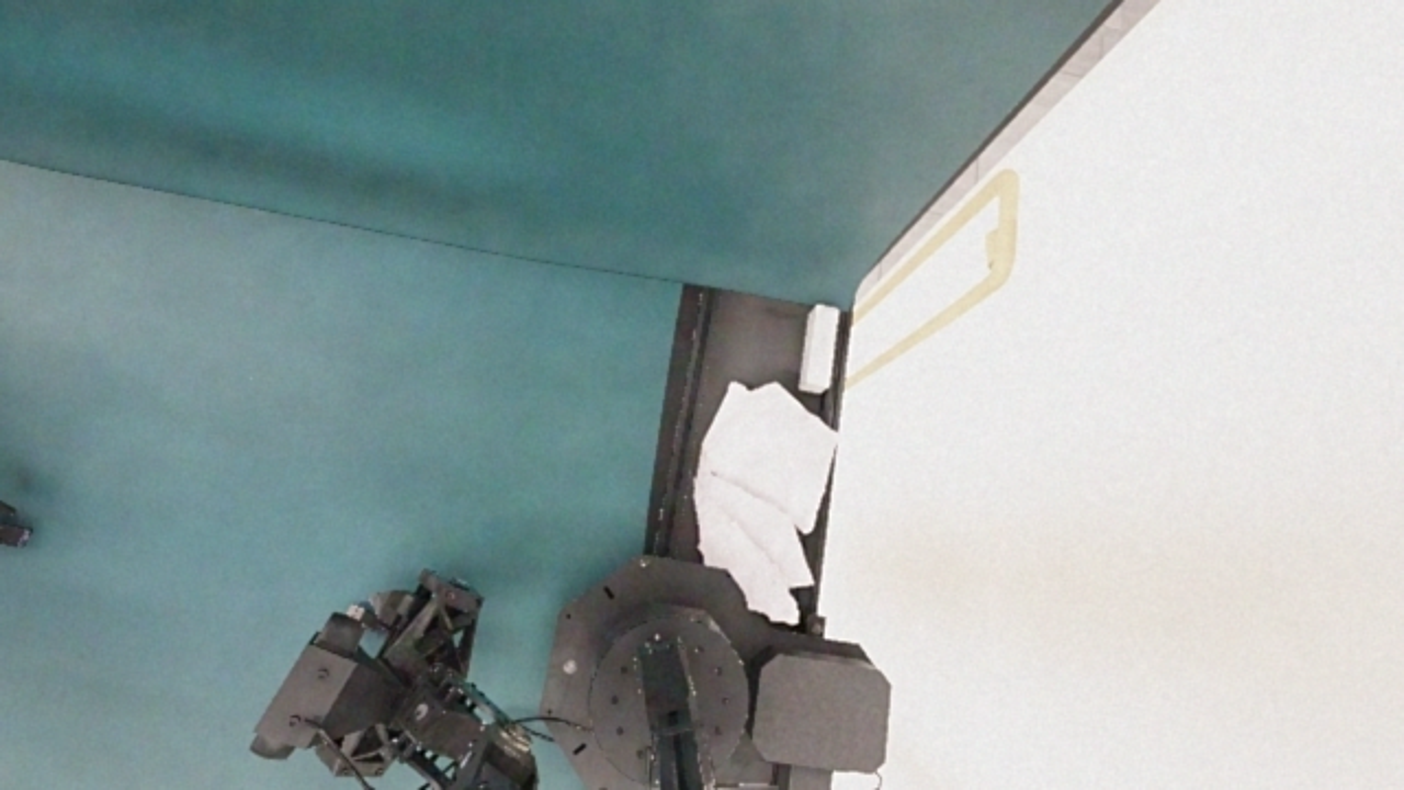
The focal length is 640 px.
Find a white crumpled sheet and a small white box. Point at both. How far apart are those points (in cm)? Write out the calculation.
White crumpled sheet: pixel (740, 446), depth ≈ 64.4 cm
Small white box: pixel (825, 317), depth ≈ 66.9 cm
Gap across the image ≈ 16.1 cm
Depth gap = 66.9 - 64.4 = 2.5 cm
Straight-line distance = sqrt(gap across the image^2 + depth gap^2) = sqrt(16.1^2 + 2.5^2) = 16.3 cm
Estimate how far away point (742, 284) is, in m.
0.67
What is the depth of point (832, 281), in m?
0.66
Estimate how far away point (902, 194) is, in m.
0.51
